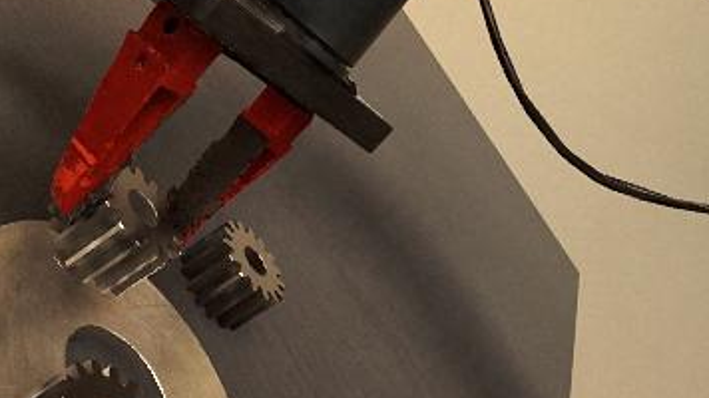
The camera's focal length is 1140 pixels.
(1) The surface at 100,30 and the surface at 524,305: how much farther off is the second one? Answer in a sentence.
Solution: The surface at 524,305 is 0.443 metres farther back.
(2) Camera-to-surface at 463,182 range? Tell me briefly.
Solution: Close to 1.082 metres.
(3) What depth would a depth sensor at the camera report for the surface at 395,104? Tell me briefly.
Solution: 1.023 metres from the camera.
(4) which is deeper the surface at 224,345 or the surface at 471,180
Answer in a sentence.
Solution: It's the surface at 471,180.
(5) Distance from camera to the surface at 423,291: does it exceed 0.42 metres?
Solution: yes
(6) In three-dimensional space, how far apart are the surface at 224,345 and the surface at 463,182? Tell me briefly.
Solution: Best guess: 0.612 metres.
